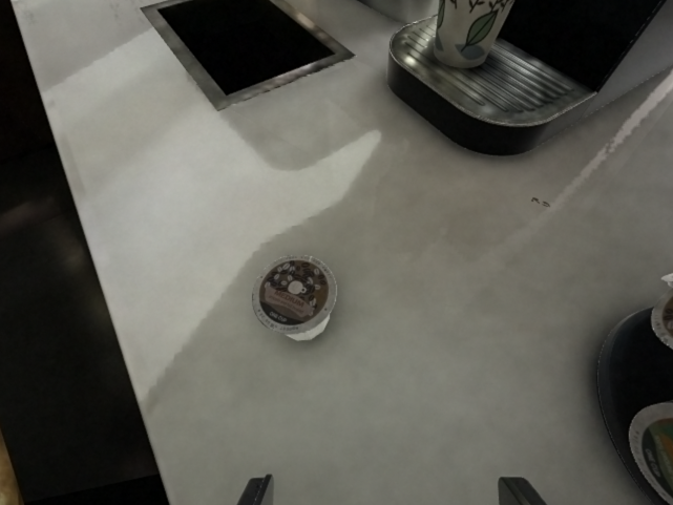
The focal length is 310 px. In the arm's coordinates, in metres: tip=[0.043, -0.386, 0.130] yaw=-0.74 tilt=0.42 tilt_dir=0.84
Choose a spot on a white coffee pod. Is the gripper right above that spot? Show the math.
White coffee pod: at (290, 286)
Where the gripper would land: (368, 466)
Error right in the image ≈ -0.047 m
Error up in the image ≈ 0.091 m
Image right, in the arm's axes = (cos(yaw), sin(yaw)) = (cos(-0.74), sin(-0.74)) = (0.738, -0.674)
Image up, in the arm's axes = (-sin(yaw), cos(yaw)) = (0.674, 0.738)
Move = error right × image right + error up × image up = -0.047 × (0.738, -0.674) + 0.091 × (0.674, 0.738) = (0.027, 0.099) m
Target = tip + move = (0.043, -0.386) + (0.027, 0.099) = (0.070, -0.287) m
Distance to move = √(0.027² + 0.099²) = 0.103 m
Lined up (within 0.02 m)? 0.103 ≥ 0.02, so no
